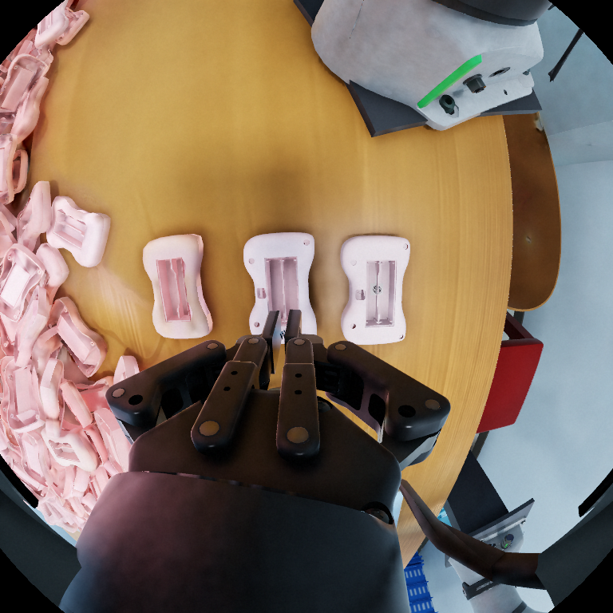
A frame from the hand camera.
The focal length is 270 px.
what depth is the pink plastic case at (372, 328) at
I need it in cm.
20.1 cm

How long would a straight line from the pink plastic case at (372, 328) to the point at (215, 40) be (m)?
0.292 m

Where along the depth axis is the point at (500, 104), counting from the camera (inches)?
5.7 in

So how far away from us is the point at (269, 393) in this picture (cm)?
9.2 cm

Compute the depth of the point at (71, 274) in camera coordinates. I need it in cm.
20.4 cm

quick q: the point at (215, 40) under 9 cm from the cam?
no

